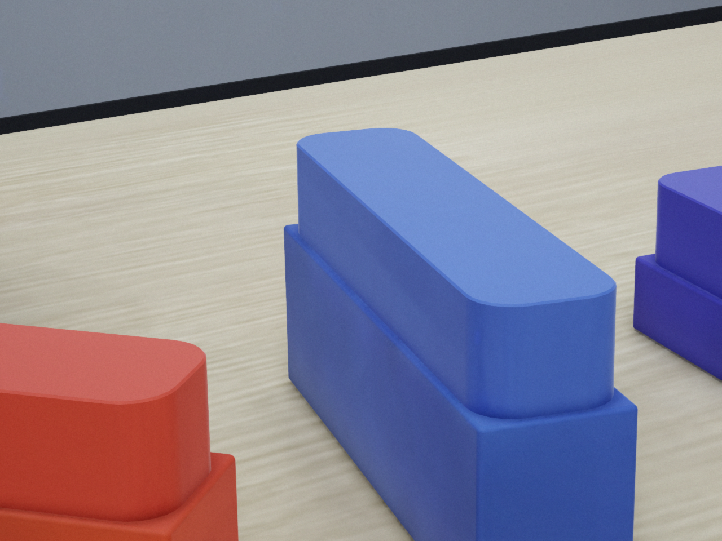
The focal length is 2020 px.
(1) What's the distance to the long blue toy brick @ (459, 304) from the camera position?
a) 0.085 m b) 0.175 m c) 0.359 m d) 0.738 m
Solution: c
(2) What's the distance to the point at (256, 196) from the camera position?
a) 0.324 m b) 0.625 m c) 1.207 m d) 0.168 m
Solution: b
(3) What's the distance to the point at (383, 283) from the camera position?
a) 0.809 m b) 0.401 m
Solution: b
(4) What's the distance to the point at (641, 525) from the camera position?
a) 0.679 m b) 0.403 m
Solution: b
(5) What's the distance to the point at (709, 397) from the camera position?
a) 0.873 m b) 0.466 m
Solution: b
